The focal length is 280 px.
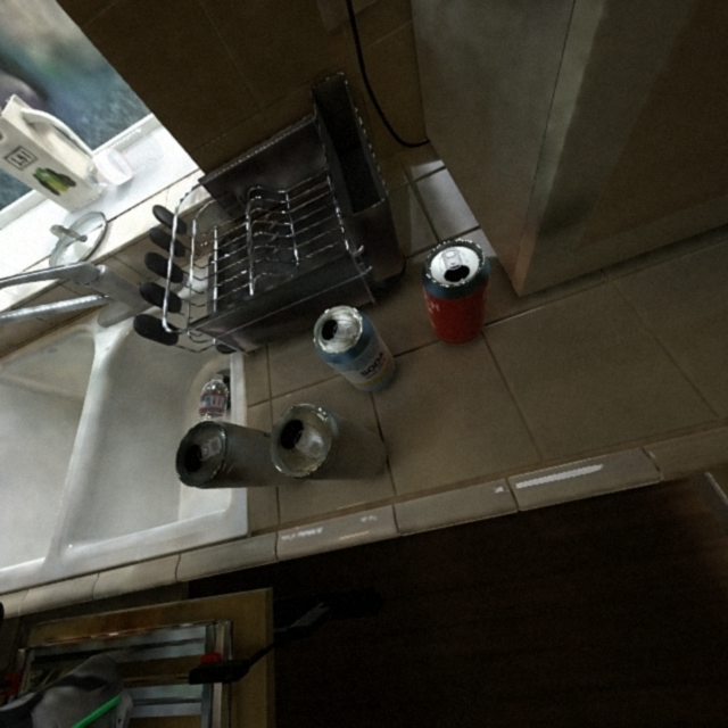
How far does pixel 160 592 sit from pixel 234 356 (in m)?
1.27

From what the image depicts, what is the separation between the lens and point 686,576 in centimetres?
83.6

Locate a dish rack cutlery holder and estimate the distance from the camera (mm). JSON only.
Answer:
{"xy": [349, 132], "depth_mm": 478}

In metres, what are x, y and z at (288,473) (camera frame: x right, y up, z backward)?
(-0.056, -0.081, -0.208)

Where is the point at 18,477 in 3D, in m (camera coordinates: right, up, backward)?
(-0.906, -0.297, -0.741)

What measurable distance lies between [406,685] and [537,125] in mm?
1457

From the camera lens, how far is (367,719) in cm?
94.9

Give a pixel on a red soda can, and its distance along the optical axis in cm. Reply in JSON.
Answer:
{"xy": [463, 265], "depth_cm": 26.8}

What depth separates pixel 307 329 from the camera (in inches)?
17.95

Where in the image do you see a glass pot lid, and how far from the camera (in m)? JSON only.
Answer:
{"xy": [87, 230], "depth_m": 0.621}

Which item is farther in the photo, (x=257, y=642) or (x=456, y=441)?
(x=257, y=642)

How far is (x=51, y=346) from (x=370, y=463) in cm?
93.0

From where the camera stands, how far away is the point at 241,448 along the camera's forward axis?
0.25 metres

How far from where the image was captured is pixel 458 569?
3.332 ft

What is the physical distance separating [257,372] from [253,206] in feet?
1.12

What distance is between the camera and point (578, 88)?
16.1cm

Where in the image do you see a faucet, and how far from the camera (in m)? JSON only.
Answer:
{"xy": [125, 309], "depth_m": 0.629}

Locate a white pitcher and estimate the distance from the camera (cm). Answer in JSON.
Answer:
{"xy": [31, 132], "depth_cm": 59.3}

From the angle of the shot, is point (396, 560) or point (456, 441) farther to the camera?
point (396, 560)

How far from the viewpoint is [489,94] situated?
0.25 metres

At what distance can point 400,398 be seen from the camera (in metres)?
0.36

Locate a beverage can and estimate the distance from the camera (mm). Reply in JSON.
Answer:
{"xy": [208, 441], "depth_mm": 245}

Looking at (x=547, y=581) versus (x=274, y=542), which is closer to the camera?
(x=274, y=542)
